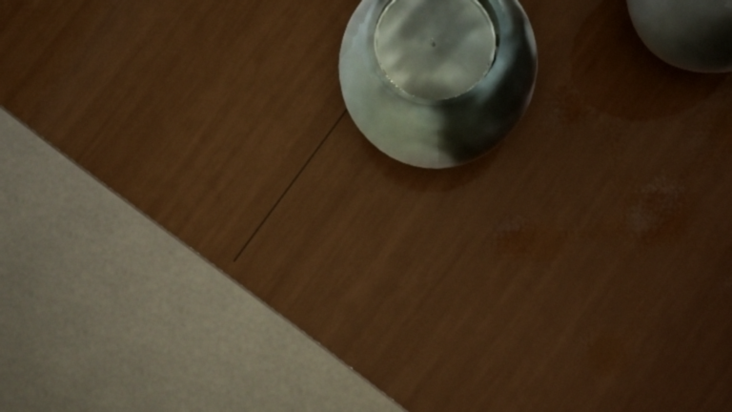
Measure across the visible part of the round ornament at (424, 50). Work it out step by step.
Real size ≈ 3.6 cm
Edges: (374, 50), (494, 50)
Size in pixels = 494 − 374 = 120 px
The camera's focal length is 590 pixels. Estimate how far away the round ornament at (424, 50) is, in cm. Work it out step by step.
Distance = focal length × real size ÷ size in pixels = 590 × 3.6 ÷ 120 = 17.7 cm
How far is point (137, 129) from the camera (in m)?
0.245
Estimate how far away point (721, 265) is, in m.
0.219
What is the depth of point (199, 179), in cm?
24.0
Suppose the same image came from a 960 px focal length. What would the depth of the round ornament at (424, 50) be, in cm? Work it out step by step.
Distance = focal length × real size ÷ size in pixels = 960 × 3.6 ÷ 120 = 28.8 cm
